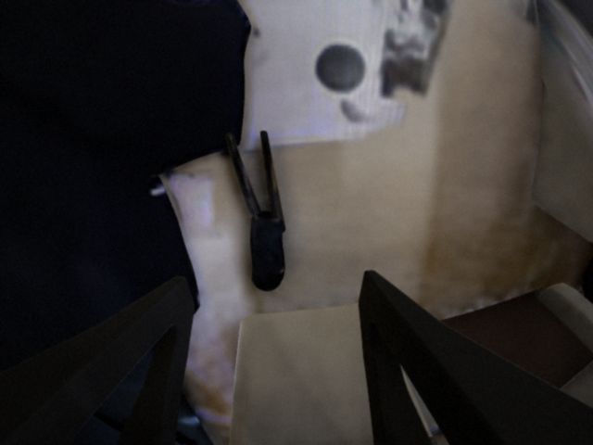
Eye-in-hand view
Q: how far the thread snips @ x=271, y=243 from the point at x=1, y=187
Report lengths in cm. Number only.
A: 15.1
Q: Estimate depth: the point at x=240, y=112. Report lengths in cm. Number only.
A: 11.3
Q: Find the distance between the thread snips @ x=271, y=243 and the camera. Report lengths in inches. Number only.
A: 5.0
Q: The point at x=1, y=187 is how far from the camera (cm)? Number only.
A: 8.8
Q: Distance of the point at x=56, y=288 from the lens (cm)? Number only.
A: 10.7
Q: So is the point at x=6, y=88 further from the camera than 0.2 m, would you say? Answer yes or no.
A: No.
